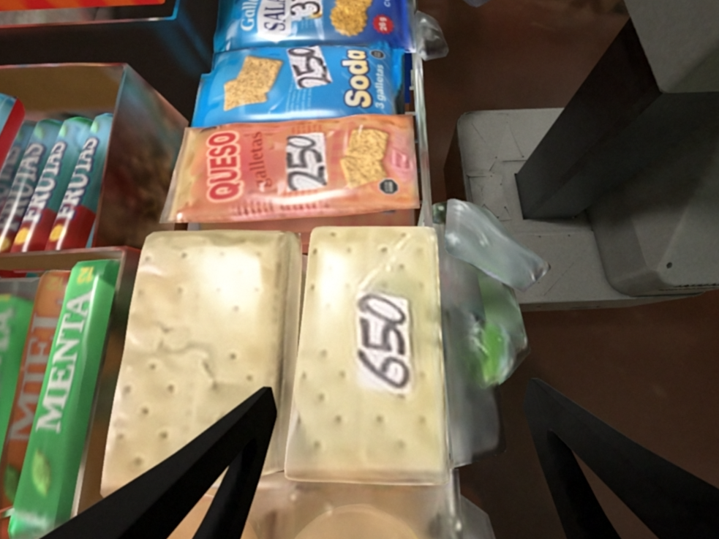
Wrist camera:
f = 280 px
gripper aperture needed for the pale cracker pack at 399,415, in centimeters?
Approx. 5.4 centimeters.
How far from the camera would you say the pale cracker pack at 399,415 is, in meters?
Approx. 0.097 meters.
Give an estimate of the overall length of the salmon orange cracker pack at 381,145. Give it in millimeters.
Approx. 120 millimeters.
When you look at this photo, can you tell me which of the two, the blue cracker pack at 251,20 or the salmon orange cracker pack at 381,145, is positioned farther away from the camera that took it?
The blue cracker pack.
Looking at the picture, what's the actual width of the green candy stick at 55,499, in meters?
Approx. 0.018 meters.
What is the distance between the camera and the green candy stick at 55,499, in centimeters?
Approx. 9.0 centimeters.
